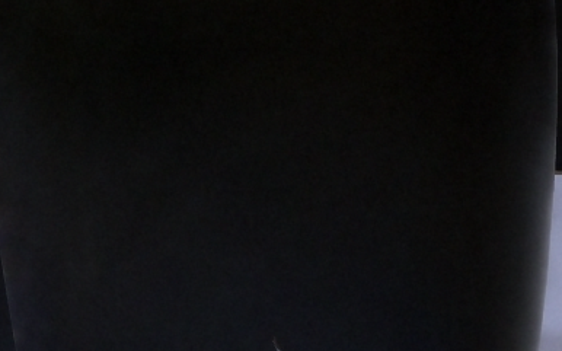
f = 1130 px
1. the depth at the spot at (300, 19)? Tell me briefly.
119 millimetres.
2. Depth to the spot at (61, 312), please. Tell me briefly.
Estimated at 141 millimetres.
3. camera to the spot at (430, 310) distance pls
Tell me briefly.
Looks like 137 millimetres.
